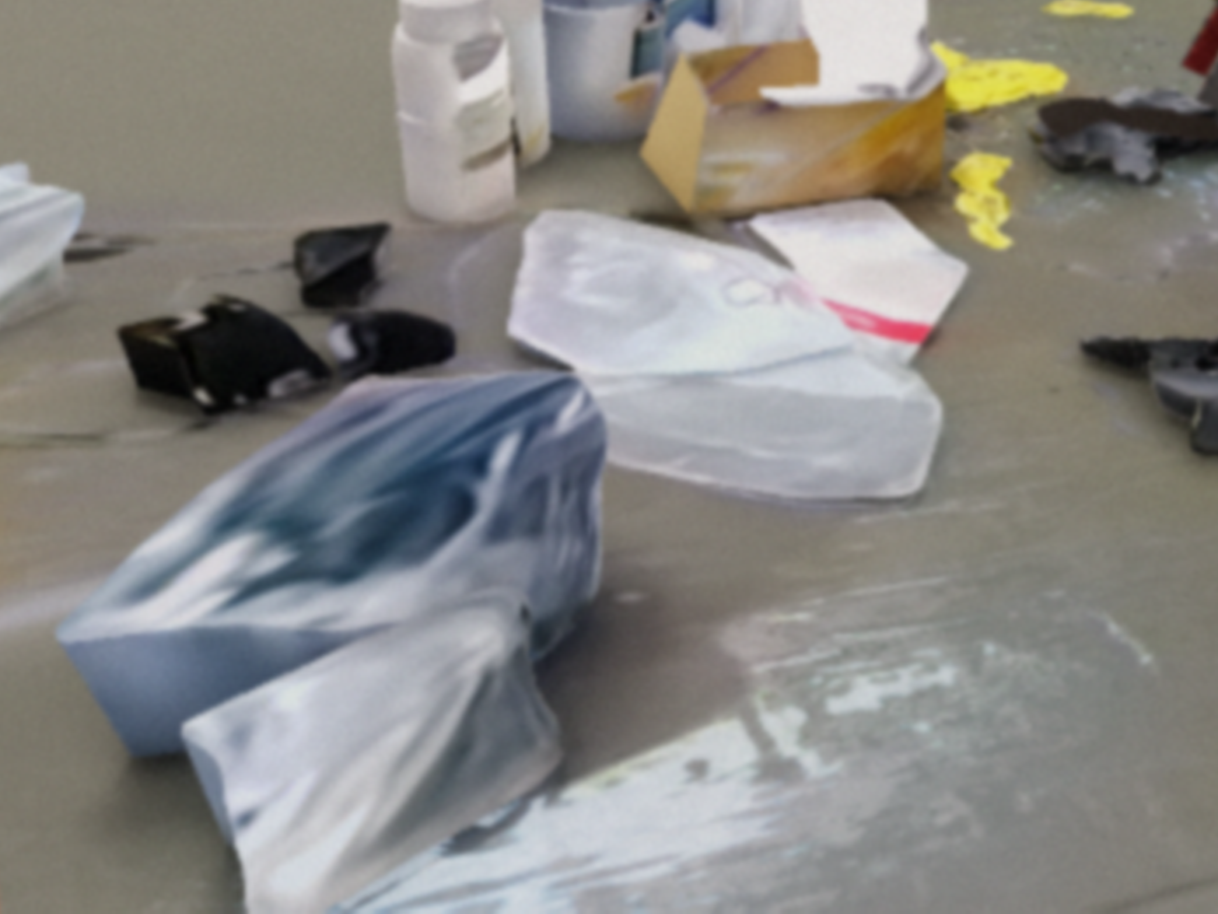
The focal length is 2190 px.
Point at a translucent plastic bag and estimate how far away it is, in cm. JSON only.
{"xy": [792, 407], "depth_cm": 141.0}
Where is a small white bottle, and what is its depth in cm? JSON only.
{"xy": [446, 61], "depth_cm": 155.7}
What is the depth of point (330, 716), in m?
1.046
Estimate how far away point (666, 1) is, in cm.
174.8
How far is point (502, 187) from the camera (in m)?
1.628
